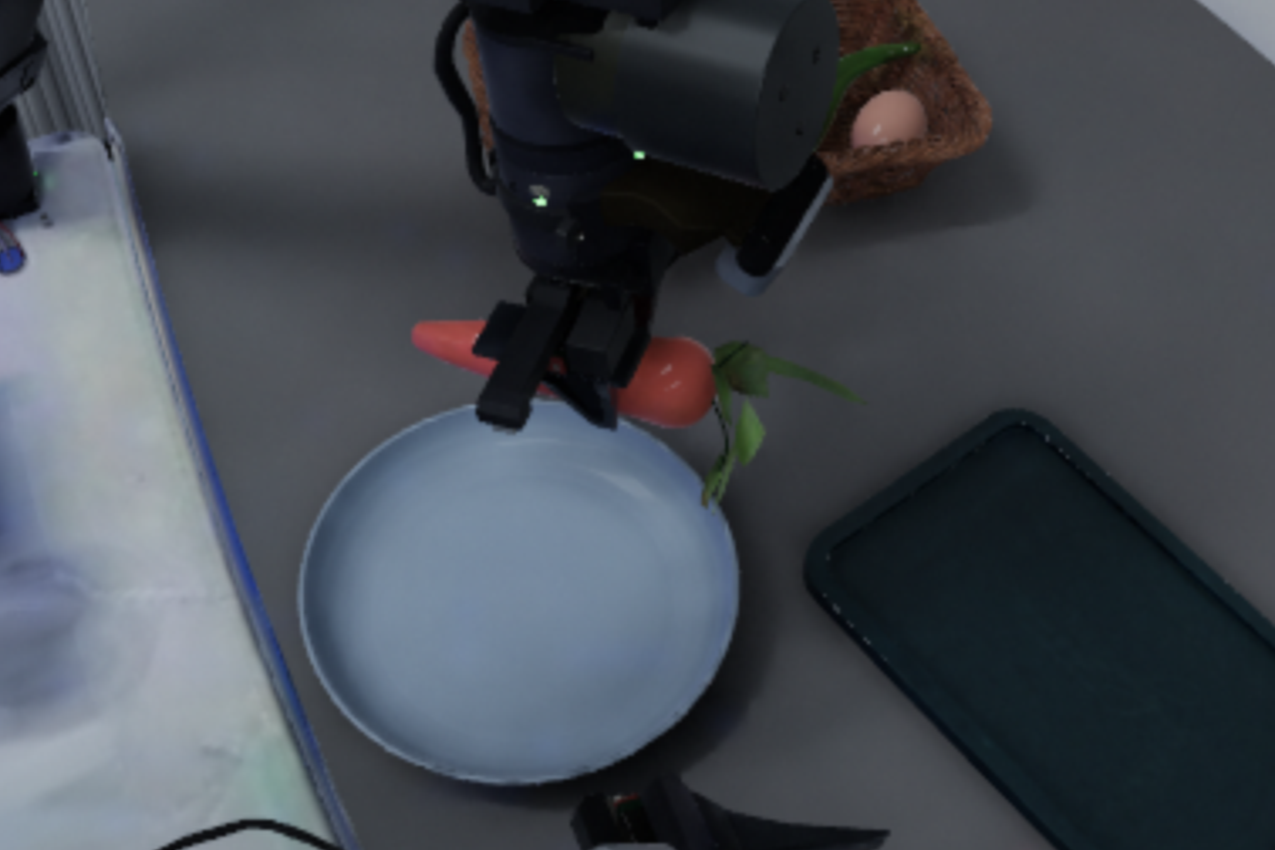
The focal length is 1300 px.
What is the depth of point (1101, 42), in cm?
92.3
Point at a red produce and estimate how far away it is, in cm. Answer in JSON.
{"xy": [676, 365], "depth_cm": 51.4}
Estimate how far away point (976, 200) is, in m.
0.792
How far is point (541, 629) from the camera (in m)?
0.565
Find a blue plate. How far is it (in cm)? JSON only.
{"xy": [544, 534], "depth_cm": 59.9}
